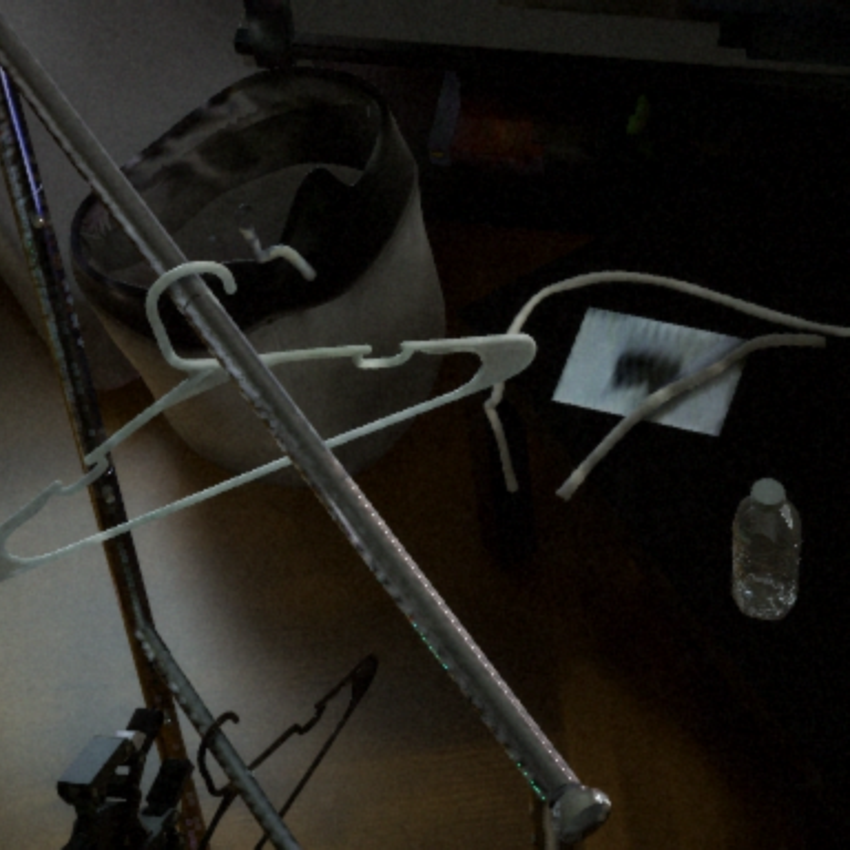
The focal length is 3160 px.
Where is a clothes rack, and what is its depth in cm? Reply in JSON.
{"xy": [541, 766], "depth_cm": 170.6}
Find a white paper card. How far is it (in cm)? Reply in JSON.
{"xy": [651, 350], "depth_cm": 333.0}
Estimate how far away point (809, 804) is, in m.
3.504
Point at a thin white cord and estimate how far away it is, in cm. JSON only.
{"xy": [689, 288], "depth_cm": 335.9}
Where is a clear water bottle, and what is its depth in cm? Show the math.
Position in the image: (762, 532)
Edges: (733, 557), (799, 557)
Apparent size = 799 - 733 = 66 px
Actual size ≈ 6.3 cm
Distance from the camera = focal length × actual size / apparent size = 3160 × 6.3 / 66 = 301.6 cm
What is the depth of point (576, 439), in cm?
328.0
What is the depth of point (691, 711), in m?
3.585
